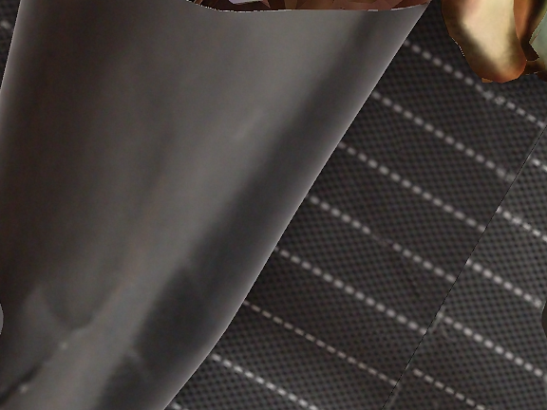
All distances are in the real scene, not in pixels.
A straight line from the spot at pixel <531, 329> to the spot at pixel <41, 253> would be sixteen centimetres long.
The 3D distance between the spot at pixel <157, 94> and the spot at pixel <173, 234> comes to three centimetres.
The camera's distance to the spot at pixel <185, 318> comes out to twelve centimetres.
Measured from the camera, the spot at pixel <531, 329> is nineteen centimetres away.
From the lens, the spot at pixel <220, 86> is about eleven centimetres away.
